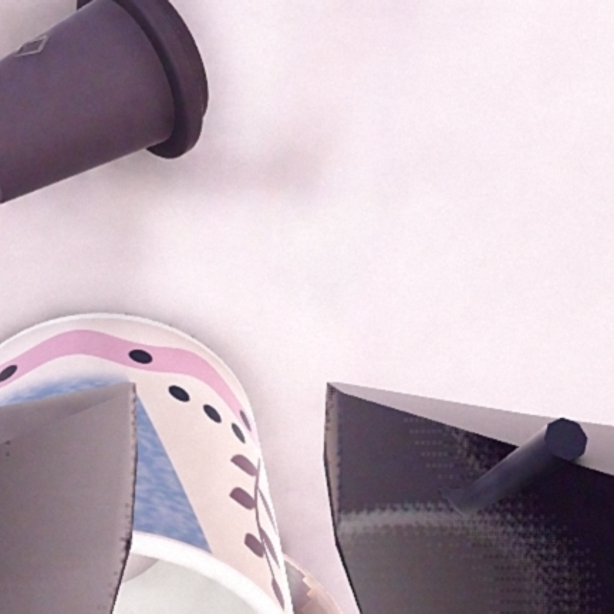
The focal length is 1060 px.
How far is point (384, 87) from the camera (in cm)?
22.4
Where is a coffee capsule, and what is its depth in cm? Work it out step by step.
Location: (97, 93)
Endpoints: (26, 42), (89, 168)
Size in pixels = √((89 − 26)² + (168 − 42)²) = 141 px
True size ≈ 2.5 cm
Depth = focal length × true size ÷ size in pixels = 1060 × 2.5 ÷ 141 = 18.8 cm
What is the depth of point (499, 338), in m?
0.259
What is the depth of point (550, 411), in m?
0.272
